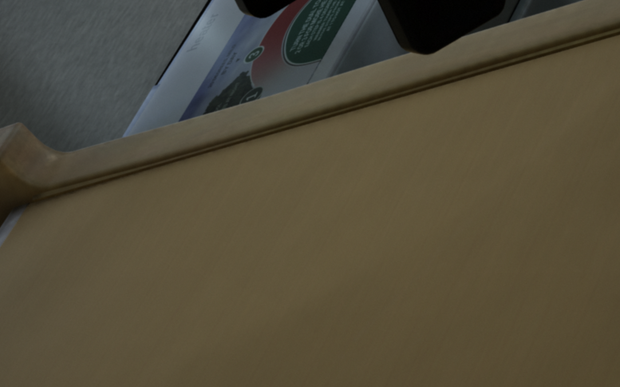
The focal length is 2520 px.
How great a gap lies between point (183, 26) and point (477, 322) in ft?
1.75

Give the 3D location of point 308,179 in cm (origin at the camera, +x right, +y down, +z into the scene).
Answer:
(-0.1, -0.4, 76.2)

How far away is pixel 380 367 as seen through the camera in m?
0.66

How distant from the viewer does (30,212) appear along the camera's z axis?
2.845 ft

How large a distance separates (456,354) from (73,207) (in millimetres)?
244

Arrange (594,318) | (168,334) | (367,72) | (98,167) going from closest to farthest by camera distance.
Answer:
(594,318)
(168,334)
(367,72)
(98,167)

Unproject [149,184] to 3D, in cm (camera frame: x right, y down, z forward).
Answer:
(-5.3, -0.3, 82.7)

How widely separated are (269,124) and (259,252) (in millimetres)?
70

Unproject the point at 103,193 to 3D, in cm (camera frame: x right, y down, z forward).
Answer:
(-6.9, 0.0, 84.4)

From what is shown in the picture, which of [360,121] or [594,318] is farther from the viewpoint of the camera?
[360,121]

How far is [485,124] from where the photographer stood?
2.370ft

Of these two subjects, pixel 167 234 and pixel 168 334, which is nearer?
pixel 168 334

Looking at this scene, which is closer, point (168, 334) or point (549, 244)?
point (549, 244)

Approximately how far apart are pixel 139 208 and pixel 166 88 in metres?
0.31

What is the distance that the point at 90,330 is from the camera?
77.0 centimetres

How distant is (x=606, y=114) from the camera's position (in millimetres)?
687

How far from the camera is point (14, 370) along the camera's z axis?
781 mm

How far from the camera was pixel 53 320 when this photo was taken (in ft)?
2.60

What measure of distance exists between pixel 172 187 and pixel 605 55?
0.17 m

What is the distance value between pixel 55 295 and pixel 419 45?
0.35 meters

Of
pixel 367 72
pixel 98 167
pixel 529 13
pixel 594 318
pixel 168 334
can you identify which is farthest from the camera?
pixel 529 13

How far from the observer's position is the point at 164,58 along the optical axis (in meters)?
1.14

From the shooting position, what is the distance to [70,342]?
0.77 m
